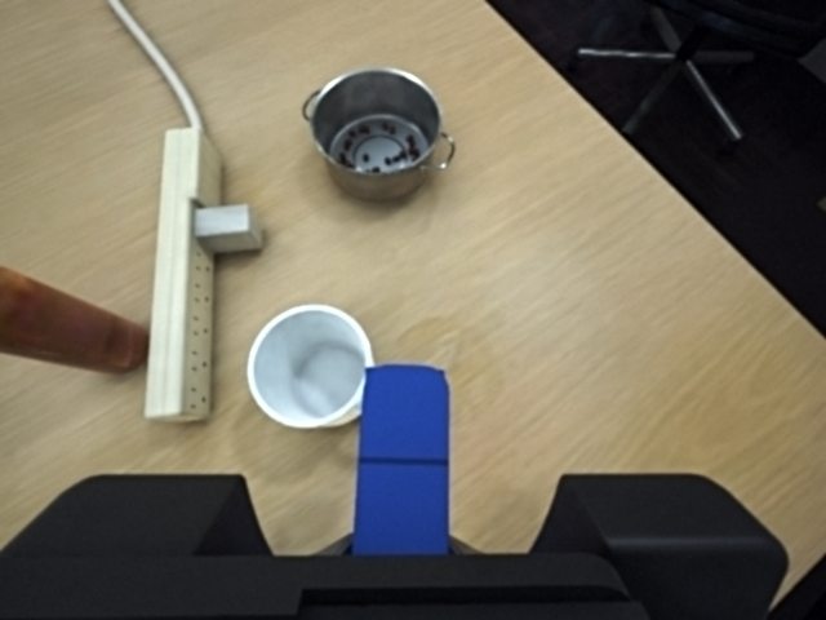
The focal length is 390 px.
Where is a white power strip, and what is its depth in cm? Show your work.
Location: (181, 324)
Opposite edges: (154, 272), (212, 276)
Span in pixels = sqrt((212 - 154)**2 + (276 - 272)**2) = 58 px
True span ~ 4.8 cm
Depth = focal length * true span / span in pixels = 390 * 4.8 / 58 = 32.3 cm
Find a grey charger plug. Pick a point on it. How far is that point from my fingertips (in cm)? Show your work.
Where the fingertips would meet: pixel (394, 543), depth ~ 14.2 cm
Grey charger plug: pixel (245, 225), depth ~ 33.6 cm
Forward = object depth - fingertip depth = 33.6 - 14.2 = 19.4 cm
Right of the fingertips ~ -13.8 cm
Down from the fingertips ~ -15.8 cm
Distance = sqrt(forward**2 + right**2 + down**2) = sqrt(19.4**2 + (-13.8)**2 + (-15.8)**2) = 28.6 cm
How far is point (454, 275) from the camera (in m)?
0.369
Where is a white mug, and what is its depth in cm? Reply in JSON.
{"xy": [332, 355], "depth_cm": 33.7}
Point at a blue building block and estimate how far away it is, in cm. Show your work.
Location: (404, 521)
Opposite edges: (357, 459), (449, 460)
Span in pixels = sqrt((449 - 357)**2 + (460 - 459)**2) = 92 px
True span ~ 2.8 cm
Depth = focal length * true span / span in pixels = 390 * 2.8 / 92 = 11.9 cm
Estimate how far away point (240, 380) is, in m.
0.335
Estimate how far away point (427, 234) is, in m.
0.382
